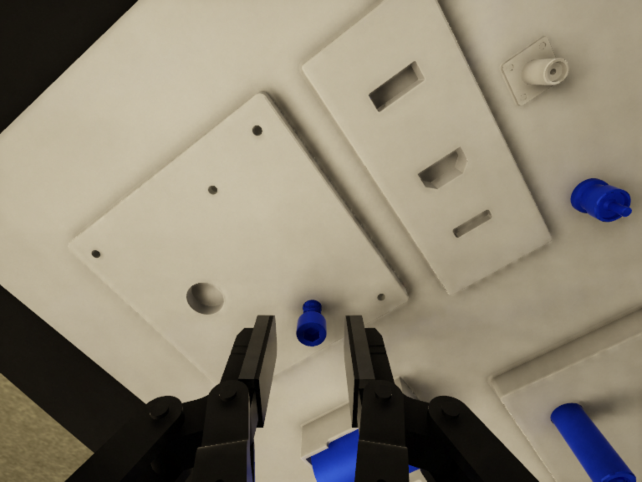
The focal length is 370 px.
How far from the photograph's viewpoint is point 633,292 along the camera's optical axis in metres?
0.18

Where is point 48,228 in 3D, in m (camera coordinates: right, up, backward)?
(-0.122, 0.005, -0.164)

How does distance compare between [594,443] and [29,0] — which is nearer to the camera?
[29,0]

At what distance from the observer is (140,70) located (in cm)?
13.8

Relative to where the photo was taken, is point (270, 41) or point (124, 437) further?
point (270, 41)

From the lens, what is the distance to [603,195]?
0.14 meters

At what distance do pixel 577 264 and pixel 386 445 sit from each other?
137 millimetres

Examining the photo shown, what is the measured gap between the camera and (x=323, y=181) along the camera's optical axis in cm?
14.7

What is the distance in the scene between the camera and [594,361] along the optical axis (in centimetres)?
17.7

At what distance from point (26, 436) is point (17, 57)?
179.9cm

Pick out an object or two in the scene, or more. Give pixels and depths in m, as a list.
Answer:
- blue cylinder (598, 465): 0.162 m
- blue screw (308, 327): 0.152 m

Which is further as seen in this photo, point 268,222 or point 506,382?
point 506,382

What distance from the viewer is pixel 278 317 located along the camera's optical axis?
0.17 m

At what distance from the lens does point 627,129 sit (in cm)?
14.6

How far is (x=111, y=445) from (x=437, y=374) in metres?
0.16

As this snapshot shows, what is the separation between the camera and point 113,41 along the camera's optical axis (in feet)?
0.44

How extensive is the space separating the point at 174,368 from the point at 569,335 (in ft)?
0.68

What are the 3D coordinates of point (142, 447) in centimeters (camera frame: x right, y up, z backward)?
(-4.6, -5.3, -9.5)
